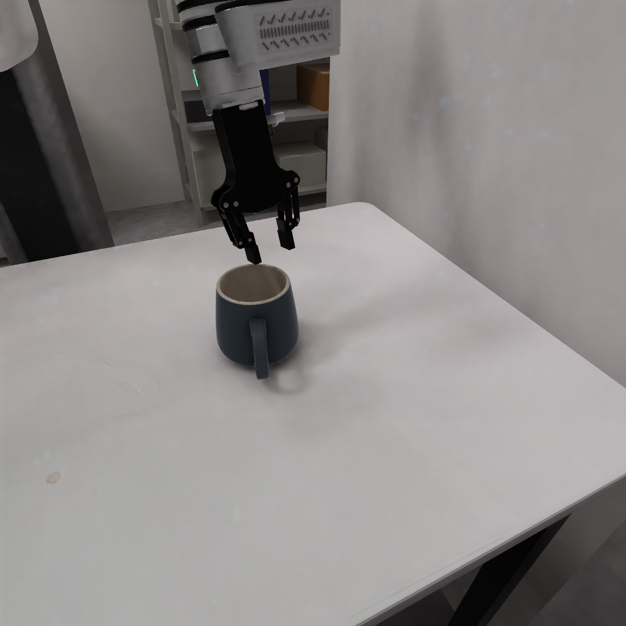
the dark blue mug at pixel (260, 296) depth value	501mm.
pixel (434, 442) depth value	385mm.
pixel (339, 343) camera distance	491mm.
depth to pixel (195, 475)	357mm.
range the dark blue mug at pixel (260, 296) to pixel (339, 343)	109mm.
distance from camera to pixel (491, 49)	487mm.
